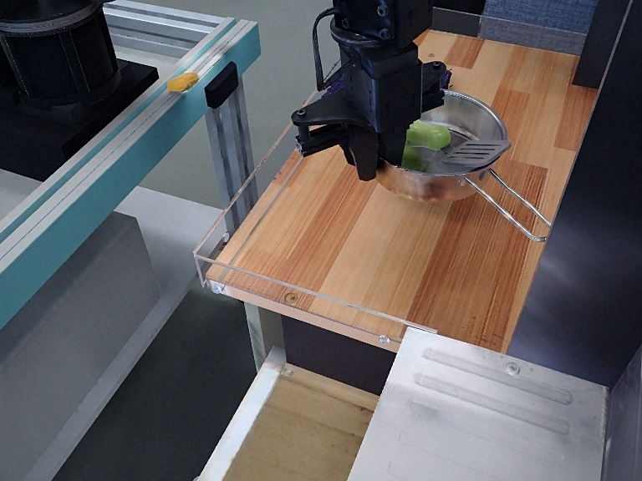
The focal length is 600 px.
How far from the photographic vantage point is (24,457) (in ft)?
2.082

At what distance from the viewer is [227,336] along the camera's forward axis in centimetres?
100.1

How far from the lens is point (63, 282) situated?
641 mm

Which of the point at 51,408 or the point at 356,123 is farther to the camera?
the point at 51,408

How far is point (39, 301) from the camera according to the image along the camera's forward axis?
0.624 m

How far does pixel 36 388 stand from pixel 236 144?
0.366 m

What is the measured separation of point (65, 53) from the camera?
486mm

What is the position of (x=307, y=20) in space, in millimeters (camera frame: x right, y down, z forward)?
(-41, -660, 1786)

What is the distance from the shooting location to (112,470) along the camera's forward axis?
846 mm

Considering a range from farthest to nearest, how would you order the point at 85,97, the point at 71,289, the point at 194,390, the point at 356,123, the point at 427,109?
the point at 194,390
the point at 71,289
the point at 85,97
the point at 427,109
the point at 356,123

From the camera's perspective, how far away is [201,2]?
1.891 m

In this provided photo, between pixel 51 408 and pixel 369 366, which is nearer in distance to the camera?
pixel 369 366

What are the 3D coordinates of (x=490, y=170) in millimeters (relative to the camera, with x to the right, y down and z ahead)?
(106, -44, 375)

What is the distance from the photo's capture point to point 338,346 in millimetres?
403

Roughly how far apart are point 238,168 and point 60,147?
314 millimetres

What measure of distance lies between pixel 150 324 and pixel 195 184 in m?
0.544

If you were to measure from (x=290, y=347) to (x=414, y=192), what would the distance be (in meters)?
0.143
